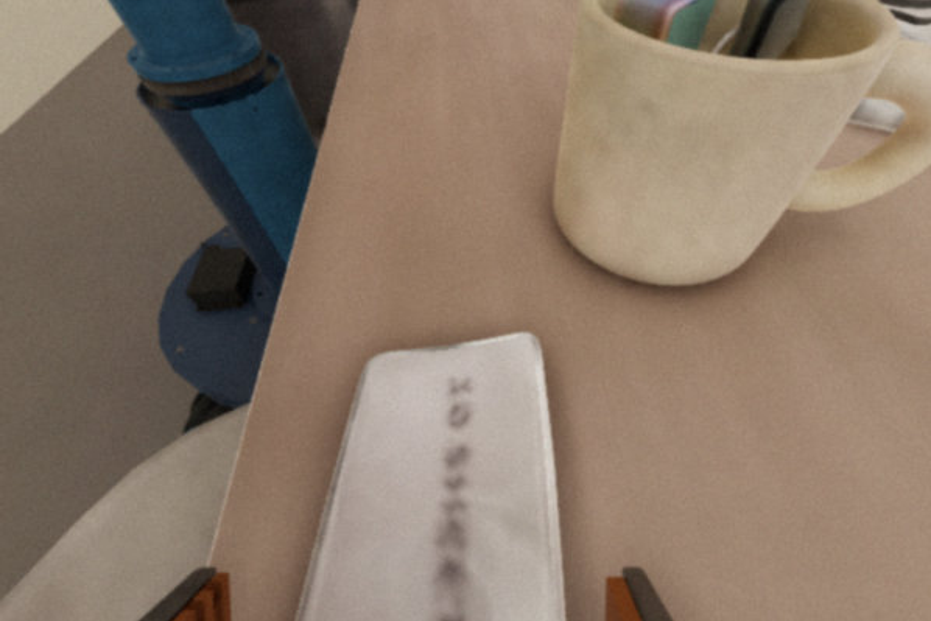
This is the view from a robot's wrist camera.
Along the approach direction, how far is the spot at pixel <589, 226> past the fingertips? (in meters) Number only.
0.090
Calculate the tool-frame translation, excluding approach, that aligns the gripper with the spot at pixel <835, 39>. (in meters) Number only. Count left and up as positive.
-0.128, 0.140
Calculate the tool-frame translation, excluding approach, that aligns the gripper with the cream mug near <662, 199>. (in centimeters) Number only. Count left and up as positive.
-6.8, 8.6
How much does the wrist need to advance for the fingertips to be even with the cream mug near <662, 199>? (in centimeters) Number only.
6.3
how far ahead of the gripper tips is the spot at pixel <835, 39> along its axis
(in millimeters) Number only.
69
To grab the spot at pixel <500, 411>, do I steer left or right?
right
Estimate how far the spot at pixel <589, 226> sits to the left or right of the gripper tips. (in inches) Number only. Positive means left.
-2.0
